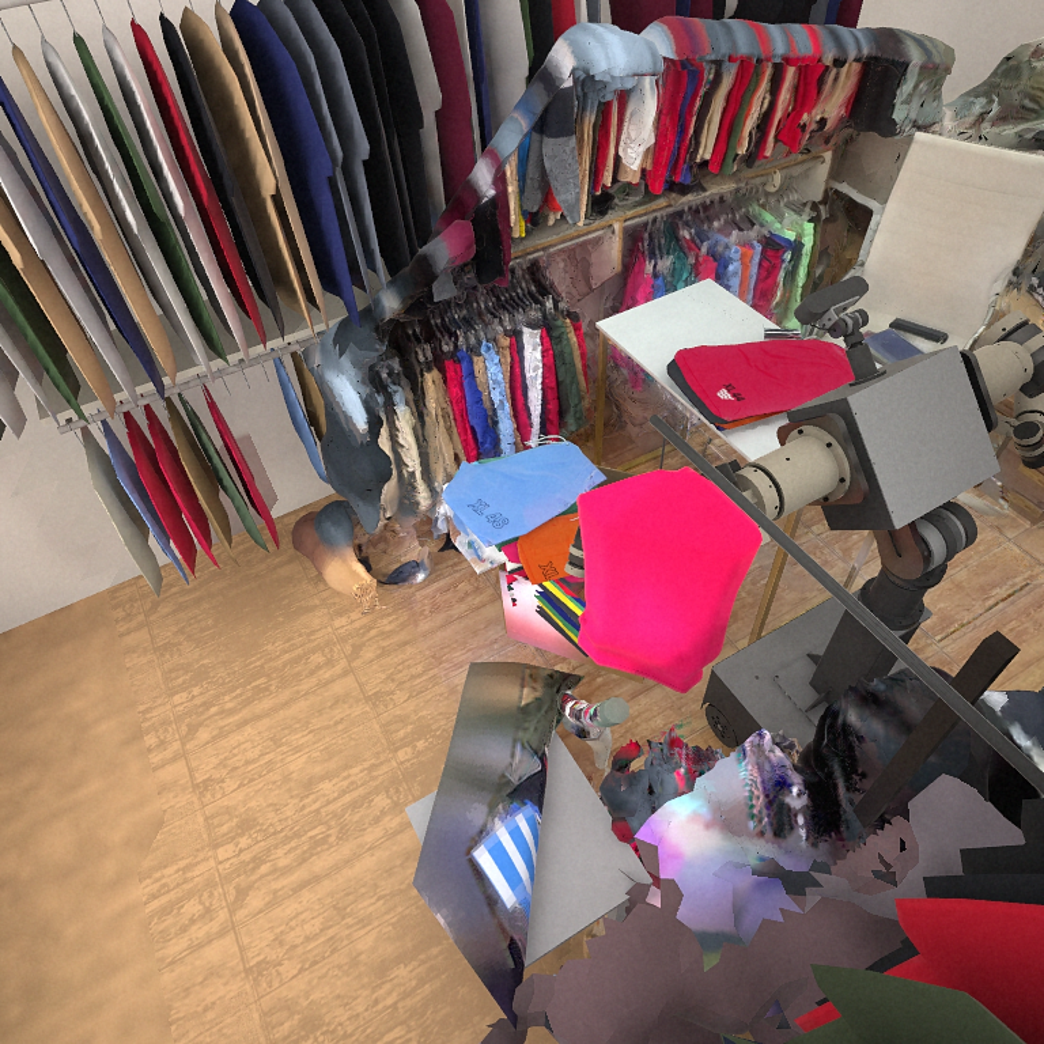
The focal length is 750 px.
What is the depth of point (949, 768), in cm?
130.5
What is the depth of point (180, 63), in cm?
154.0
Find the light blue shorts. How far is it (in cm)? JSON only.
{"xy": [503, 499], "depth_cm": 216.3}
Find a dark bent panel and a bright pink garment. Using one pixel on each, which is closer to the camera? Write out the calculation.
Dark bent panel: pixel (485, 914), depth ≈ 152.2 cm
Bright pink garment: pixel (647, 536), depth ≈ 118.8 cm
Depths: 118.8 < 152.2
Closer: bright pink garment
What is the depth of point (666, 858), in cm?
139.7
